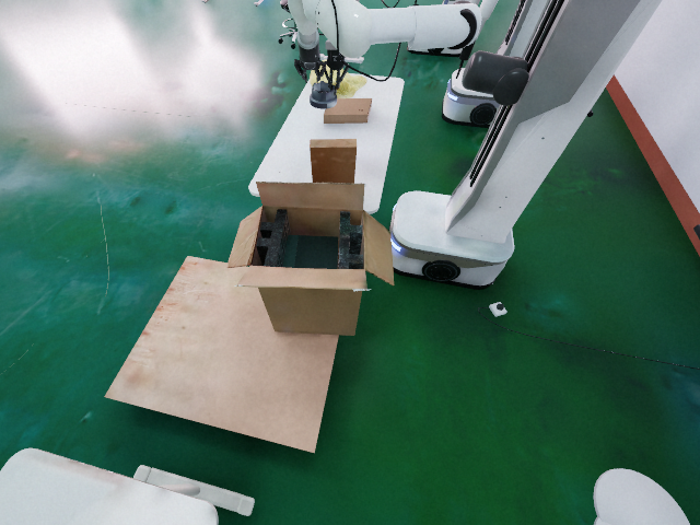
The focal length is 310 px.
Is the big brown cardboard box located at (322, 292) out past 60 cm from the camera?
yep
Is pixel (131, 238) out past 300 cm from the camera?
nope
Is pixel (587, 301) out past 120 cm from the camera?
yep
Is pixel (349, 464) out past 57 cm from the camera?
yep
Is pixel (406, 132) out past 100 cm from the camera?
yep
